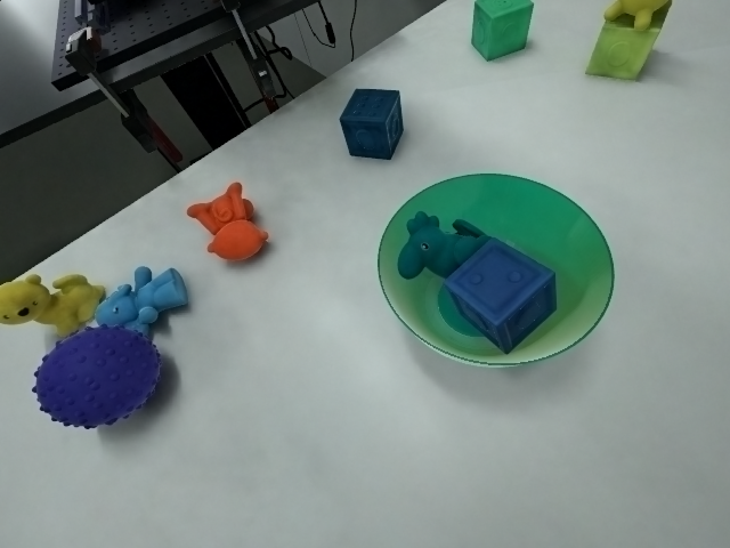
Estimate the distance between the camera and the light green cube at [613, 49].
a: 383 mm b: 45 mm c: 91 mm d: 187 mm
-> a
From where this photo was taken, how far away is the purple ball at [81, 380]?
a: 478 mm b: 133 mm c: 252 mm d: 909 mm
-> c
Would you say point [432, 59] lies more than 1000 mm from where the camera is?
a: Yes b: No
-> b
